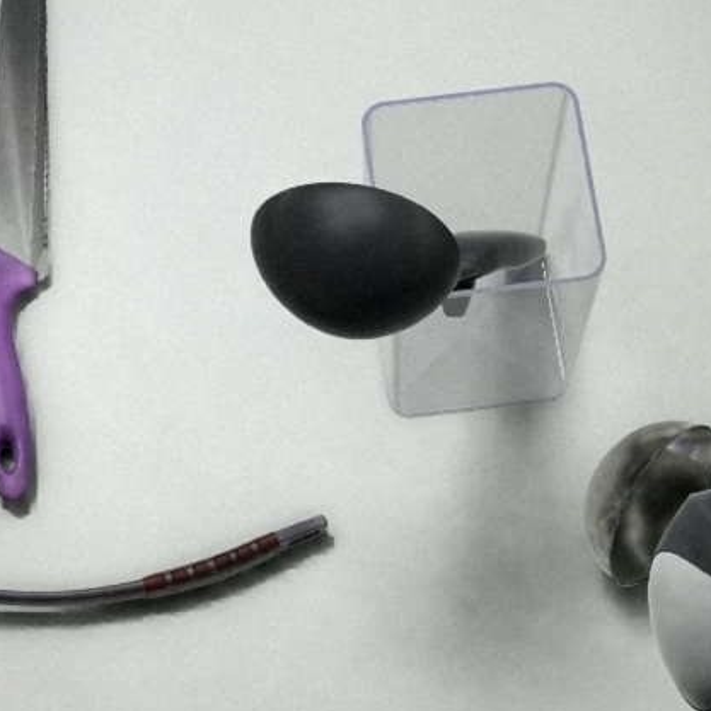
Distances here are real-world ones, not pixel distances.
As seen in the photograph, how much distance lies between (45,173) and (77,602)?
9.46 inches

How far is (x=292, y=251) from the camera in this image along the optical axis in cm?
146.8

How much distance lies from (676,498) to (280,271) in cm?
32.2

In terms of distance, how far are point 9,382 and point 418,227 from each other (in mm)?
328

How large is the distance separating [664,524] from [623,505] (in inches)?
3.34

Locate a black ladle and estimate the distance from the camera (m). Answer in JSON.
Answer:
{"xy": [350, 283], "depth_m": 1.462}

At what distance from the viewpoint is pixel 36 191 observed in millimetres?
1766

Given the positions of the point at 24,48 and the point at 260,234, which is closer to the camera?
the point at 260,234

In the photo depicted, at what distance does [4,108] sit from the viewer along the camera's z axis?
1.784 meters

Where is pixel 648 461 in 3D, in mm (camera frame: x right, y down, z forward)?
(141, 51, 1631)

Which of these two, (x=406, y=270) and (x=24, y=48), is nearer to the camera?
(x=406, y=270)

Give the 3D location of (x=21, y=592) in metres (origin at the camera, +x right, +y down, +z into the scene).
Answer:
(-0.164, 0.117, 1.665)

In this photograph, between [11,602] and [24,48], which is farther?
[24,48]

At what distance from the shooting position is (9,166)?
5.809 feet

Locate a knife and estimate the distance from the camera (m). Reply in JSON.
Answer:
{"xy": [17, 62], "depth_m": 1.795}

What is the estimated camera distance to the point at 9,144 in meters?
1.776

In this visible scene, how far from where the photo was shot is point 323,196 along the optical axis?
1464 mm

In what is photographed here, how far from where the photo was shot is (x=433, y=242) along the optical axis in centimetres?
146.5

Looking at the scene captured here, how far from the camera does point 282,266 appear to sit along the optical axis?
1474 mm
